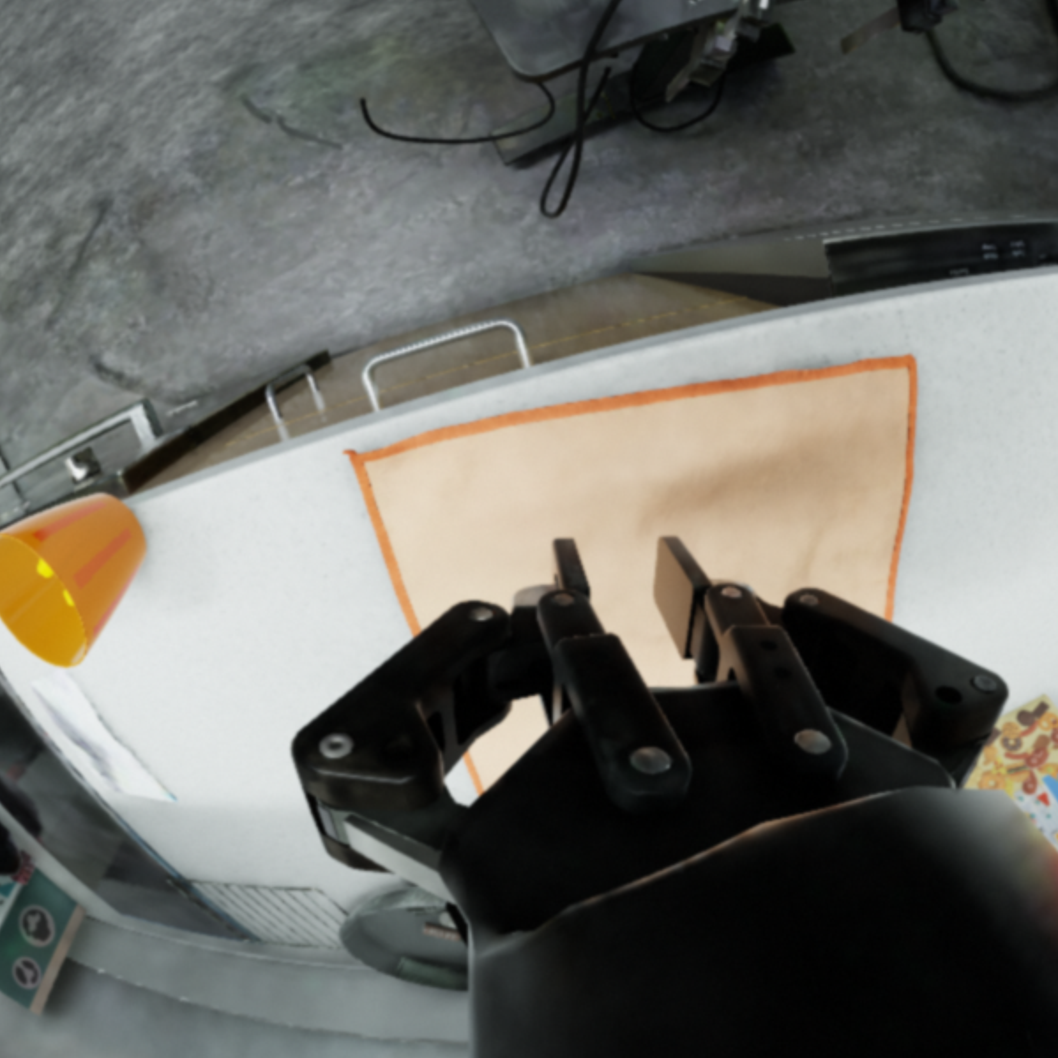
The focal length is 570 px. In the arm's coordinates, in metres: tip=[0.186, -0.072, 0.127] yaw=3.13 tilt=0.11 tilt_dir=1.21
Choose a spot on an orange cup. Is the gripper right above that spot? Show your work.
Orange cup: pixel (64, 537)
Spot straight below the gripper: (589, 465)
Offset right in the picture ≈ -0.248 m
Offset up in the picture ≈ -0.015 m
Picture right, in the arm's axes = (cos(yaw), sin(yaw)) = (cos(3.13), sin(3.13)) = (-1.000, 0.012)
Picture up, in the arm's axes = (-sin(yaw), cos(yaw)) = (-0.012, -1.000)
Move = offset right × picture right + offset up × picture up = -0.248 × (-1.000, 0.012) + (-0.015) × (-0.012, -1.000) = (0.248, 0.012) m
Goal = tip + move = (0.186, -0.072) + (0.248, 0.012) = (0.434, -0.060) m
Length of the move = √(0.248² + 0.012²) = 0.248 m
Lined up (within 0.02 m)? 0.248 ≥ 0.02, so no
